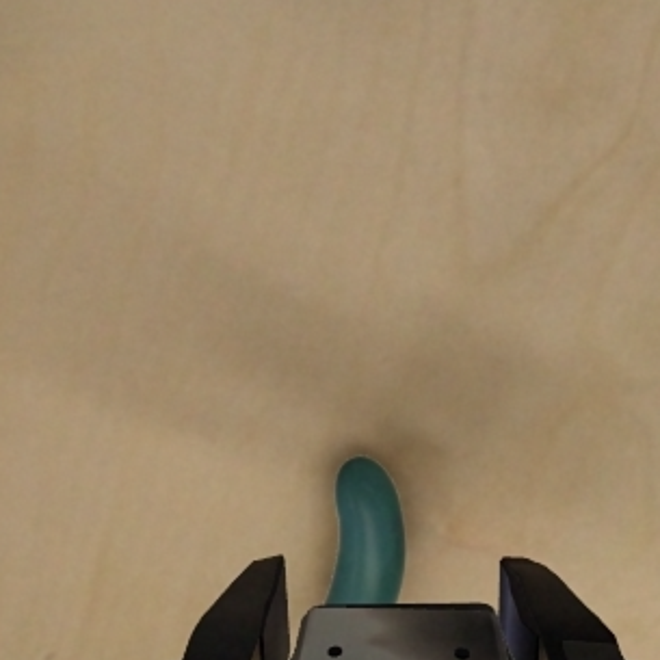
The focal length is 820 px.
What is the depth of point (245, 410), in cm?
26.7
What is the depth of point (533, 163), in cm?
25.5
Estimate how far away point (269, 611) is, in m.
0.154
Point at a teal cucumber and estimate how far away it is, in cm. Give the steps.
Location: (371, 539)
Opposite edges: (337, 529), (406, 536)
Size in the image = √((406 − 337)² + (536 − 529)²) = 69 px
Actual size ≈ 2.2 cm
Distance from the camera = focal length × actual size ÷ size in the image = 820 × 2.2 ÷ 69 = 26.1 cm
